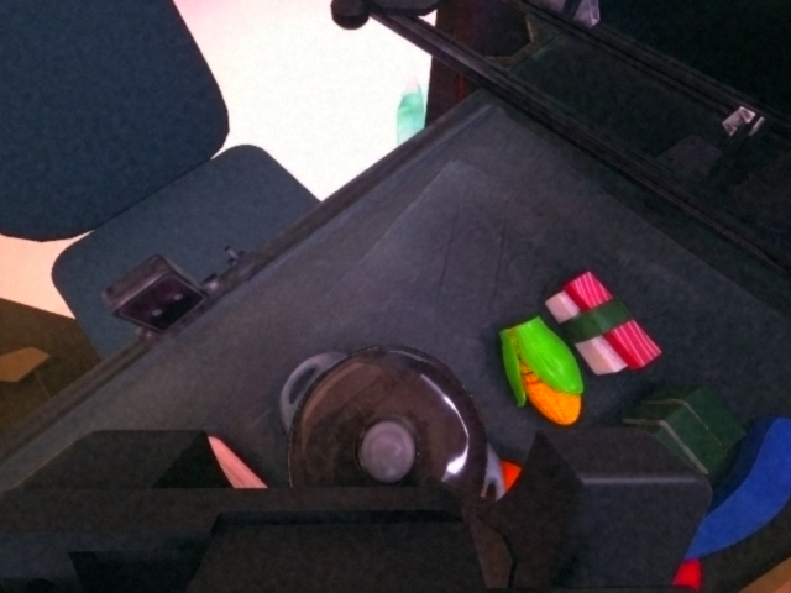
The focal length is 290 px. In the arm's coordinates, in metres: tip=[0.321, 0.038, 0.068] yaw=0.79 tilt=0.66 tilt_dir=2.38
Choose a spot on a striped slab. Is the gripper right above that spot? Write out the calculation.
Striped slab: pixel (637, 357)
Spot straight below the gripper: (378, 480)
Gap right in the picture ~ 0.186 m
Gap up in the picture ~ 0.070 m
Picture right, in the arm's axes = (cos(yaw), sin(yaw)) = (cos(0.79), sin(0.79)) = (0.704, 0.710)
Picture up, in the arm's axes = (-sin(yaw), cos(yaw)) = (-0.710, 0.704)
Move = gap right * picture right + gap up * picture up = 0.186 * (0.704, 0.710) + 0.070 * (-0.710, 0.704) = (0.081, 0.181) m
Target = tip + move = (0.321, 0.038) + (0.081, 0.181) = (0.402, 0.219) m
Distance to move = sqrt(0.081**2 + 0.181**2) = 0.198 m
Lined up (within 0.02 m)? 0.198 >= 0.02, so no
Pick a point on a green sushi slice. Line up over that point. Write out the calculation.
Green sushi slice: pixel (676, 419)
Spot straight below the gripper: (378, 480)
Gap right in the picture ~ 0.197 m
Gap up in the picture ~ 0.028 m
Picture right, in the arm's axes = (cos(yaw), sin(yaw)) = (cos(0.79), sin(0.79)) = (0.704, 0.710)
Picture up, in the arm's axes = (-sin(yaw), cos(yaw)) = (-0.710, 0.704)
Move = gap right * picture right + gap up * picture up = 0.197 * (0.704, 0.710) + 0.028 * (-0.710, 0.704) = (0.119, 0.160) m
Target = tip + move = (0.321, 0.038) + (0.119, 0.160) = (0.440, 0.198) m
Distance to move = sqrt(0.119**2 + 0.160**2) = 0.199 m
Lined up before moving (within 0.02 m)? 0.199 >= 0.02, so no
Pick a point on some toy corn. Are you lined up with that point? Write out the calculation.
Toy corn: pixel (545, 345)
Spot straight below the gripper: (378, 480)
Gap right in the picture ~ 0.116 m
Gap up in the picture ~ 0.077 m
Picture right, in the arm's axes = (cos(yaw), sin(yaw)) = (cos(0.79), sin(0.79)) = (0.704, 0.710)
Picture up, in the arm's axes = (-sin(yaw), cos(yaw)) = (-0.710, 0.704)
Move = gap right * picture right + gap up * picture up = 0.116 * (0.704, 0.710) + 0.077 * (-0.710, 0.704) = (0.027, 0.137) m
Target = tip + move = (0.321, 0.038) + (0.027, 0.137) = (0.348, 0.175) m
Distance to move = sqrt(0.027**2 + 0.137**2) = 0.140 m
Lined up (within 0.02 m)? 0.140 >= 0.02, so no
